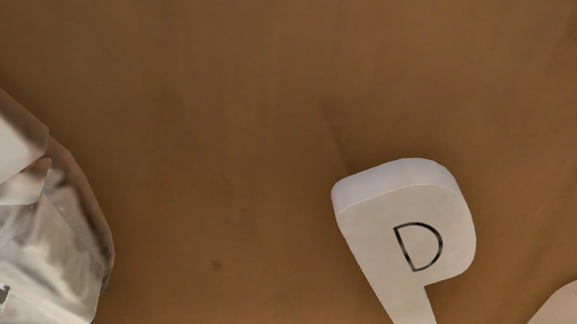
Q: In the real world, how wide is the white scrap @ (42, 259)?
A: 1.8 cm
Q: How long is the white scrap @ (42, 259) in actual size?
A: 2.5 cm
